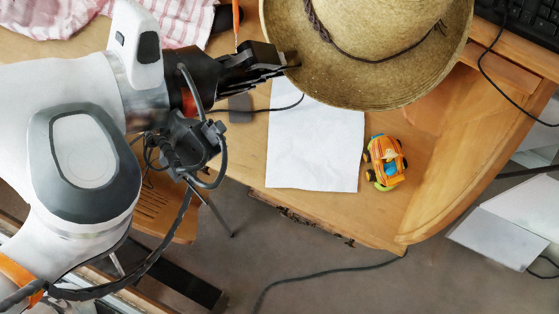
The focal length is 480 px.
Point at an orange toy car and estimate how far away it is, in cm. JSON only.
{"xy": [395, 164], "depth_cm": 108.1}
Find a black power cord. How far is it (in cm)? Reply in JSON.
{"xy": [267, 109], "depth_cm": 108.0}
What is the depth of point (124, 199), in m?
0.420
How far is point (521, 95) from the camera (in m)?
0.817
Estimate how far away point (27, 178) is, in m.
0.402
